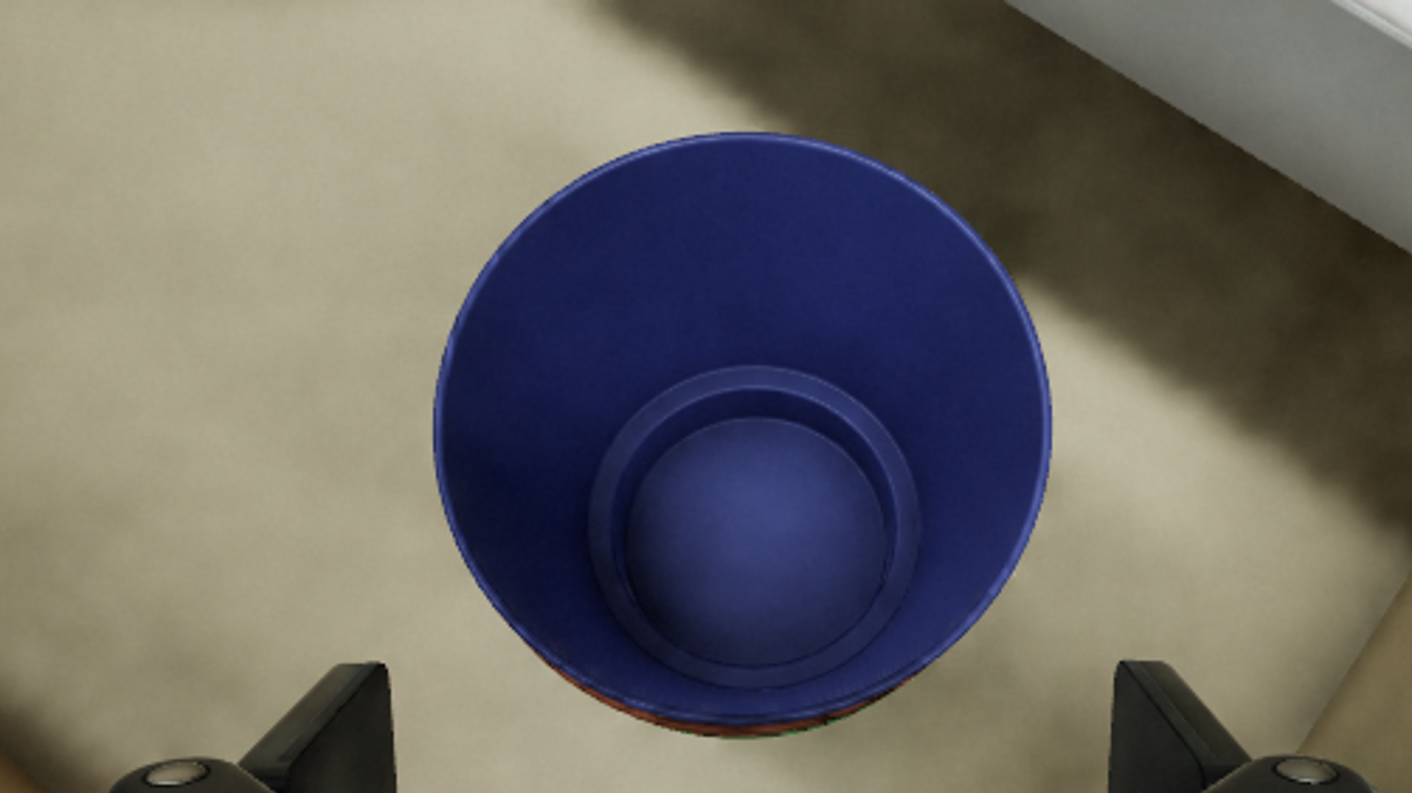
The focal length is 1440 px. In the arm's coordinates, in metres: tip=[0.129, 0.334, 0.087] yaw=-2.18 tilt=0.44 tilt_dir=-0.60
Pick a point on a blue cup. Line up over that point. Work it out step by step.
Blue cup: at (682, 330)
Where the gripper would land: (753, 706)
Gap right in the picture ≈ -0.012 m
Gap up in the picture ≈ 0.063 m
Picture right, in the arm's axes = (cos(yaw), sin(yaw)) = (cos(-2.18), sin(-2.18)) = (-0.572, -0.820)
Picture up, in the arm's axes = (-sin(yaw), cos(yaw)) = (0.820, -0.572)
Move = gap right * picture right + gap up * picture up = -0.012 * (-0.572, -0.820) + 0.063 * (0.820, -0.572) = (0.059, -0.026) m
Goal = tip + move = (0.129, 0.334) + (0.059, -0.026) = (0.188, 0.308) m
Distance to move = sqrt(0.059^2 + (-0.026)^2) = 0.064 m
Already lined up (within 0.02 m)? 0.064 >= 0.02, so no
